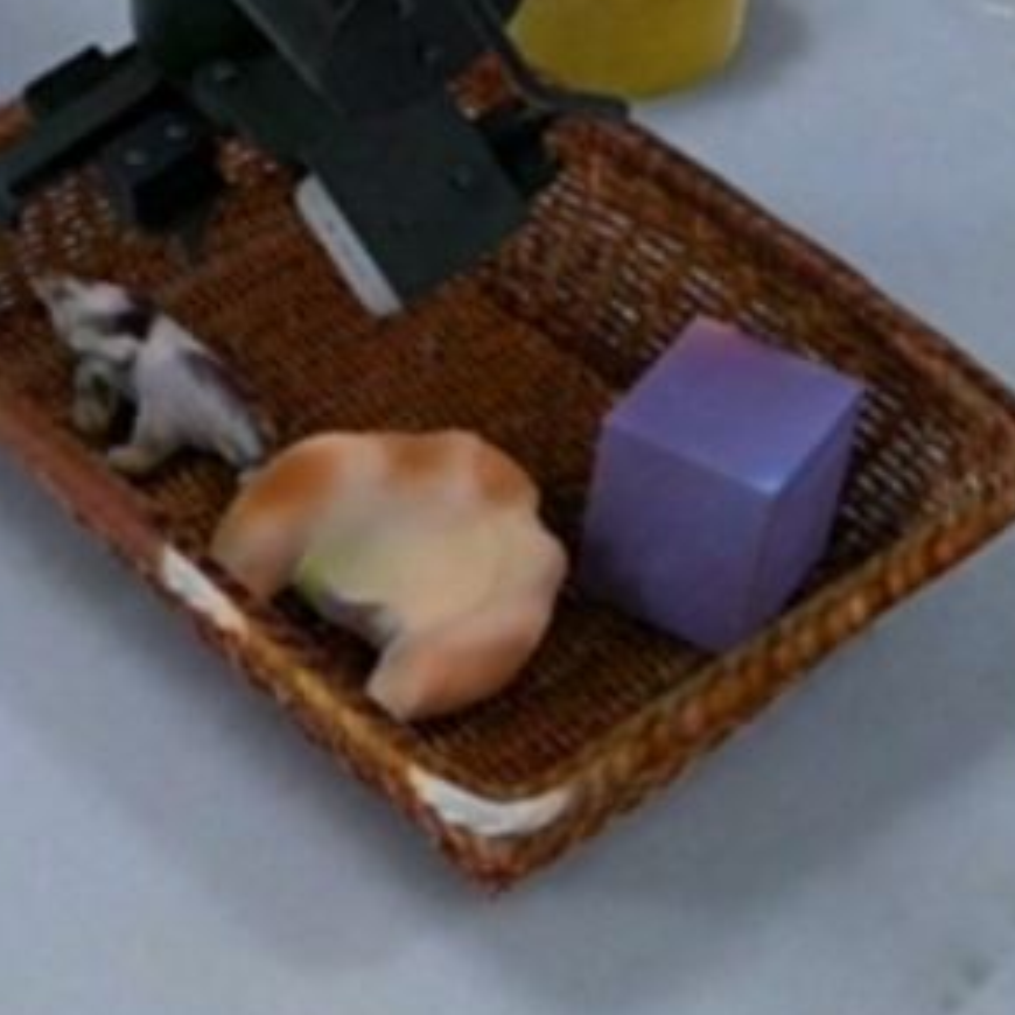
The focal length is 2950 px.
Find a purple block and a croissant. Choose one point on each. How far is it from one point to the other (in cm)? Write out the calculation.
Purple block: at (663, 530), depth ~ 86.9 cm
Croissant: at (341, 523), depth ~ 87.4 cm
Difference across the image ~ 9.5 cm
Depth difference = 87.4 - 86.9 = 0.5 cm
Total distance = sqrt(difference across the image**2 + depth difference**2) = sqrt(9.5**2 + 0.5**2) = 9.5 cm
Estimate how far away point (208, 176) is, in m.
0.800
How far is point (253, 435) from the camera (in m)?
0.921
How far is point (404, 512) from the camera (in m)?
0.866
